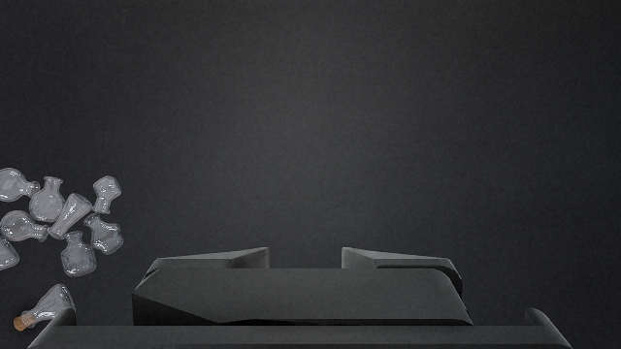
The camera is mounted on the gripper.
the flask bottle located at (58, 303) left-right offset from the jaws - left by 13.7 cm
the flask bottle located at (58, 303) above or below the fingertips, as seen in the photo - below
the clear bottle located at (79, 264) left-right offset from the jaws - left by 12.6 cm
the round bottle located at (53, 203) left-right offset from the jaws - left by 14.5 cm
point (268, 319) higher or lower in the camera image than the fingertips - lower
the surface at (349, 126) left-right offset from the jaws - right by 2.5 cm
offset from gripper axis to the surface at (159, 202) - left by 8.7 cm, down by 1.2 cm
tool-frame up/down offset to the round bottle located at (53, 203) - down by 1.0 cm
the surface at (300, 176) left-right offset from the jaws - left by 0.4 cm
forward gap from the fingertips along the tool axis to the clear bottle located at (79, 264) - 8.3 cm
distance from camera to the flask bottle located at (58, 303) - 29.1 cm
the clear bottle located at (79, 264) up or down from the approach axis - down
